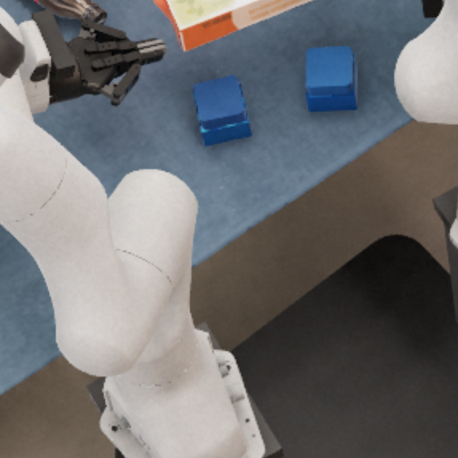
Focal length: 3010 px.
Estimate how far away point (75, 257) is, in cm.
334.7
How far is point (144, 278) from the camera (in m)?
3.401
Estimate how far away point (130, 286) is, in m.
3.382
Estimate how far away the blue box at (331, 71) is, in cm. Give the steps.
True size ≈ 8.6 cm
Edge pixels: (331, 46), (331, 111)
Size in the image = 111 - 46 = 65 px
Depth = focal length × true size / size in the image = 3010 × 8.6 / 65 = 398.2 cm
